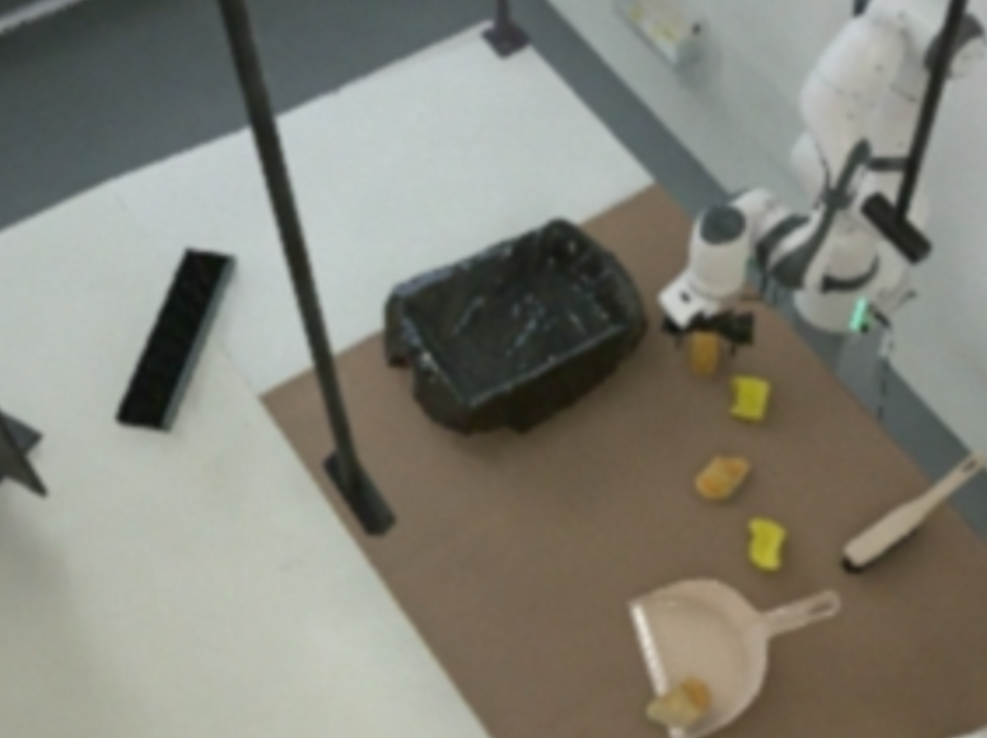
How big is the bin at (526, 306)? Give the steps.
Real size ≈ 40.1 cm
Edges: (413, 378), (636, 286)
Size in pixels = √((636 − 413)² + (378 − 286)²) = 241 px
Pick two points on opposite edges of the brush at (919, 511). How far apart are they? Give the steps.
Real size ≈ 28.1 cm
Edges: (843, 566), (986, 463)
Size in pixels = √((986 − 843)² + (566 − 463)²) = 176 px
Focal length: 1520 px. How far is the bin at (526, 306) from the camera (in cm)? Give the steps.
Distance = focal length × real size ÷ size in pixels = 1520 × 40.1 ÷ 241 = 252.9 cm
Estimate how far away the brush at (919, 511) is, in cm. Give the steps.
Distance = focal length × real size ÷ size in pixels = 1520 × 28.1 ÷ 176 = 242.7 cm
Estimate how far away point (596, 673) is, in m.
2.235
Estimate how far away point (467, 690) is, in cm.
220.6
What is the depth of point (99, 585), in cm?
226.1
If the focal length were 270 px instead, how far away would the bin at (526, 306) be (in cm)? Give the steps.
Distance = focal length × real size ÷ size in pixels = 270 × 40.1 ÷ 241 = 44.9 cm
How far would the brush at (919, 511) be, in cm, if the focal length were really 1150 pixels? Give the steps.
Distance = focal length × real size ÷ size in pixels = 1150 × 28.1 ÷ 176 = 183.6 cm
